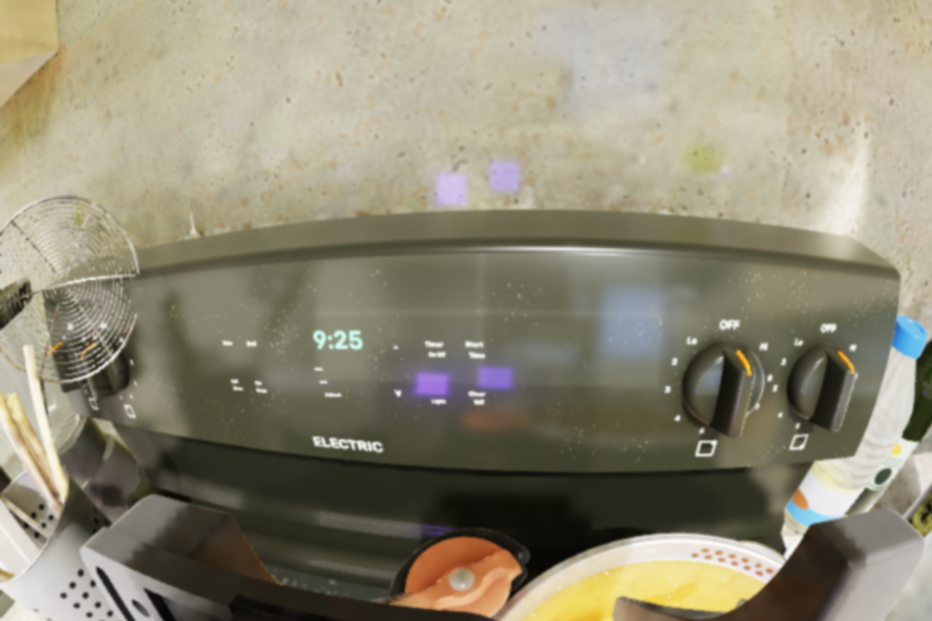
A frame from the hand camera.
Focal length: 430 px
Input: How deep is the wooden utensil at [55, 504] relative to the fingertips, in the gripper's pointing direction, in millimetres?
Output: 36 millimetres
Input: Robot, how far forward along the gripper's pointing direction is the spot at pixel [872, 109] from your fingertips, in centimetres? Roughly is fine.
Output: 17 centimetres
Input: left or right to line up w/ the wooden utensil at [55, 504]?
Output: Left
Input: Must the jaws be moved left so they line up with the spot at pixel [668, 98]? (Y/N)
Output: N
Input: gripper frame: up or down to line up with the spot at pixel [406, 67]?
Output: Up
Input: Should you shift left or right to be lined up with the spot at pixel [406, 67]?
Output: Left
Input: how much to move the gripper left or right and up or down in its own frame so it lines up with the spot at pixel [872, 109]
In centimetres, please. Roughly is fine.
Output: 29 centimetres to the right and 26 centimetres up
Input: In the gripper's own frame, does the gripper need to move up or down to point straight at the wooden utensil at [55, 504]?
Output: Down
